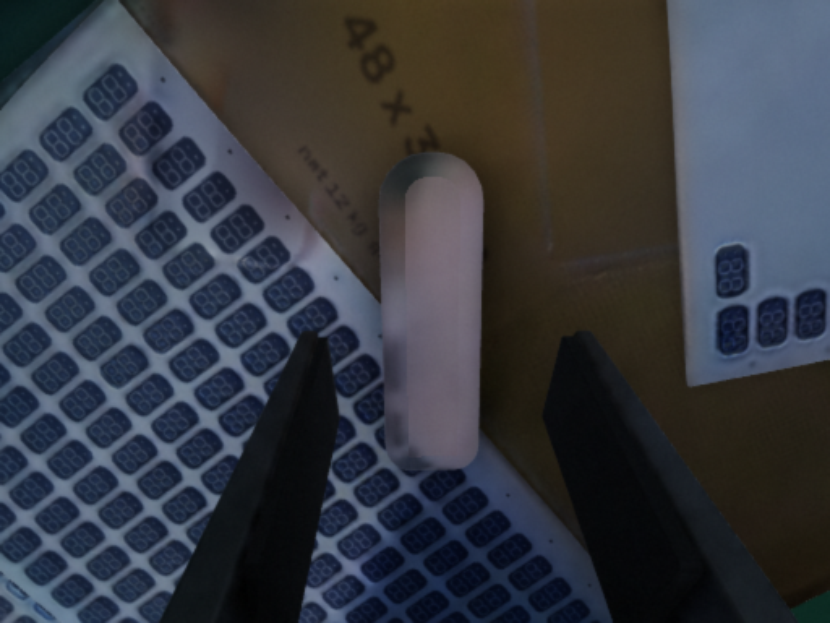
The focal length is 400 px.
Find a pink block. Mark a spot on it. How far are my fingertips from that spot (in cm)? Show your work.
Where the fingertips would meet: at (444, 378), depth ≈ 10.3 cm
Pink block: at (430, 283), depth ≈ 11.2 cm
Forward = object depth - fingertip depth = 11.2 - 10.3 = 0.9 cm
Right of the fingertips ≈ -0.3 cm
Down from the fingertips ≈ -2.5 cm
Straight-line distance = √(forward² + right² + down²) = √(0.9² + (-0.3)² + (-2.5)²) = 2.7 cm
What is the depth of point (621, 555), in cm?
6.8
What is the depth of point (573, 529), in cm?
15.9
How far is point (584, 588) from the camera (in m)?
0.162
